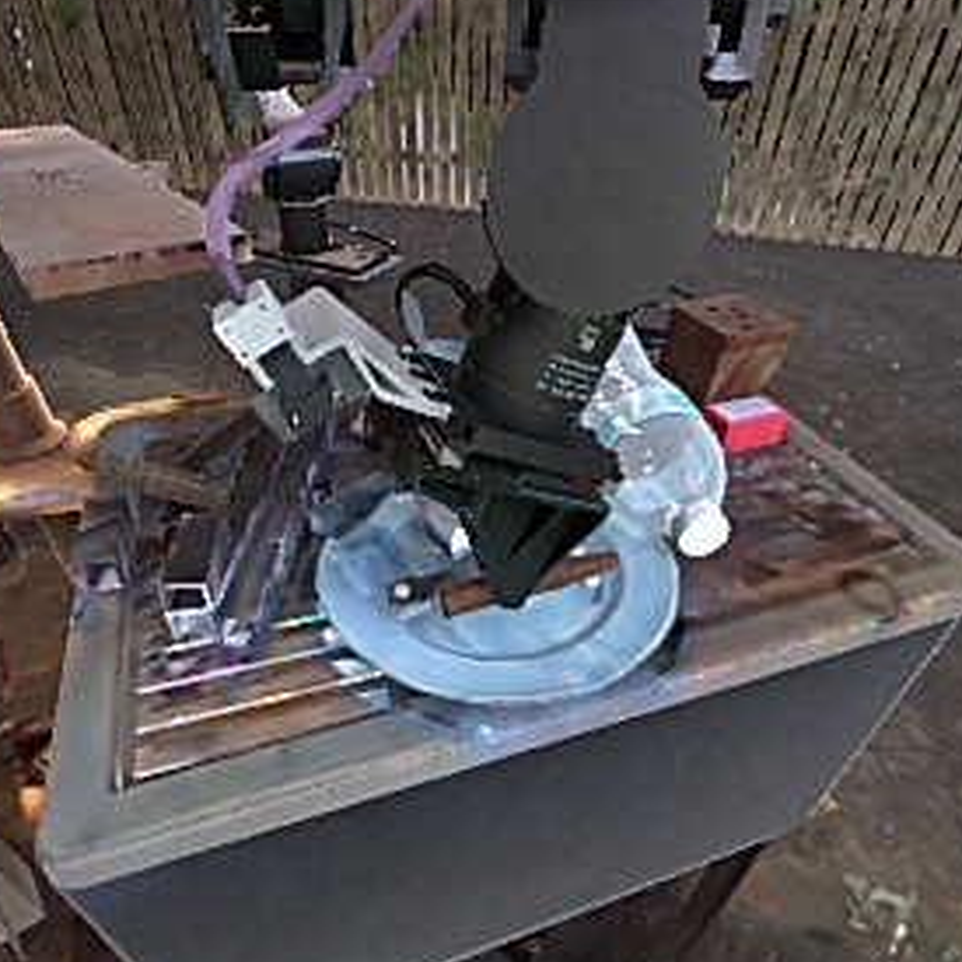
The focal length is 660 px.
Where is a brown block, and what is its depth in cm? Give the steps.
Position in the image: (718, 330)
Edges: (666, 329), (776, 373)
Size in pixels = sqrt((776 - 666)^2 + (373 - 329)^2) = 118 px
Physical size ≈ 9.3 cm
Depth = focal length * physical size / size in pixels = 660 * 9.3 / 118 = 52.0 cm
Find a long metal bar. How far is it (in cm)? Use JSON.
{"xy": [260, 575], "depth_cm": 37.9}
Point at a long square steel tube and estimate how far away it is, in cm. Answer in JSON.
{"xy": [253, 487], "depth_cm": 44.3}
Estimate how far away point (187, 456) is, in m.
0.439
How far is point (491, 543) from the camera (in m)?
0.308
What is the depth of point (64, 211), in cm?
47.1
